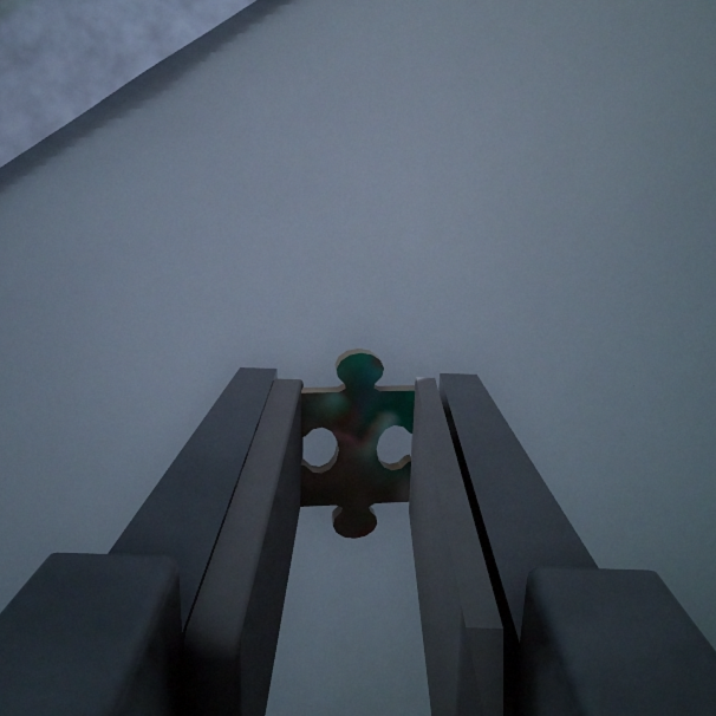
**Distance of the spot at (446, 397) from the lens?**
2.9 in.

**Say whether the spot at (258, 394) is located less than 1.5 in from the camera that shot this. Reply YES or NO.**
NO.

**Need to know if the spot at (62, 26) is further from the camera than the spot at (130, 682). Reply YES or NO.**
YES.

